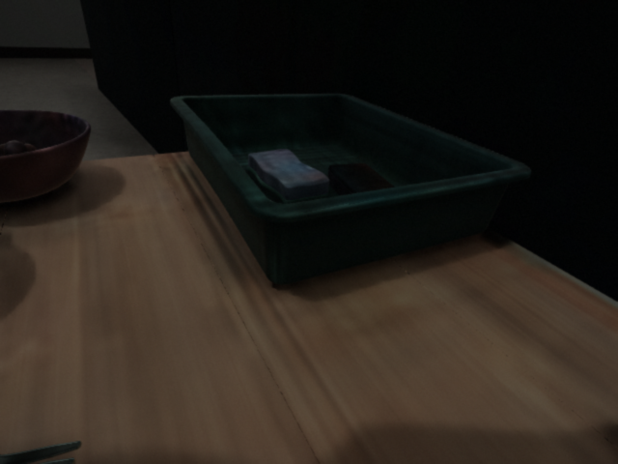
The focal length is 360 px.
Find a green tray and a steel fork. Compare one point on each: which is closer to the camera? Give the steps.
Green tray: at (323, 239), depth ~ 26.6 cm
Steel fork: at (71, 446), depth ~ 14.9 cm
Depths: 14.9 < 26.6
Closer to the camera: steel fork
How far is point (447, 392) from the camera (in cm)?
21.4
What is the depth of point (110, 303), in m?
0.253
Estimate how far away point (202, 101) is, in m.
0.470
